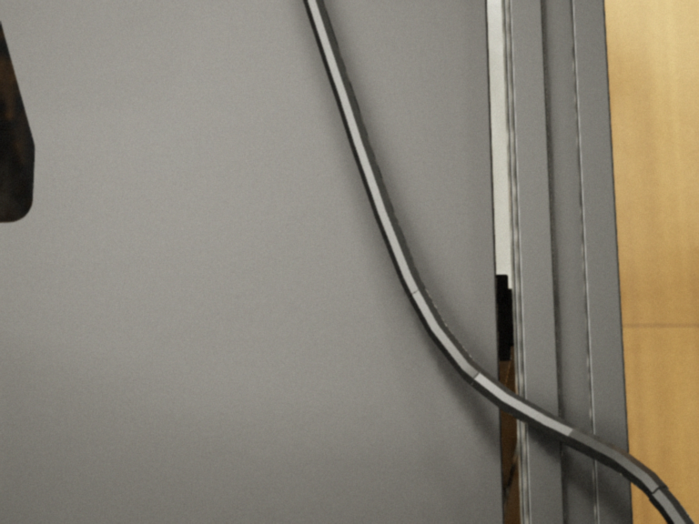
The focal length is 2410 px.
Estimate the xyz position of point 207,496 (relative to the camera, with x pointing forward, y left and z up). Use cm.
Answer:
(71.8, 4.2, -7.0)

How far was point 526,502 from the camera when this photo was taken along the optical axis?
699 mm

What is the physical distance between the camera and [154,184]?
2.482ft

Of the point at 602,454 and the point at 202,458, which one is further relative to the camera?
the point at 202,458

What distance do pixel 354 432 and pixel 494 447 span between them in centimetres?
4.2

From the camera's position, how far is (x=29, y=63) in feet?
2.533

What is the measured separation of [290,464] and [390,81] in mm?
131

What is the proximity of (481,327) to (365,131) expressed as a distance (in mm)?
73

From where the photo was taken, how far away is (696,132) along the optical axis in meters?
1.609

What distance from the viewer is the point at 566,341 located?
71.7 cm

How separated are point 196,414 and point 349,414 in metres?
0.046

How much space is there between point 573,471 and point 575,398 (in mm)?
23

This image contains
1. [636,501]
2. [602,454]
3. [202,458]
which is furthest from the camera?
[636,501]

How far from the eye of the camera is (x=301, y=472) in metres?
0.721

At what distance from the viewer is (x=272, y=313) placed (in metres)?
0.740

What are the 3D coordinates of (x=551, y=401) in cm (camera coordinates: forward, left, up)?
(70.5, -5.9, -4.1)

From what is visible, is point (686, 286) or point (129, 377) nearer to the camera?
point (129, 377)

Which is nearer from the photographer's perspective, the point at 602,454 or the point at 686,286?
the point at 602,454

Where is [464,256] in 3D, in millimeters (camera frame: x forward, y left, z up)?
(748, -36, 2)

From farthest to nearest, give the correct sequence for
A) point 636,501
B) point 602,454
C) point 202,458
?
point 636,501
point 202,458
point 602,454

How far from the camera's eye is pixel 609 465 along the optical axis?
675mm

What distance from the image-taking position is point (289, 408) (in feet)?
2.391

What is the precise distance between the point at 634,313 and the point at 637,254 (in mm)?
41
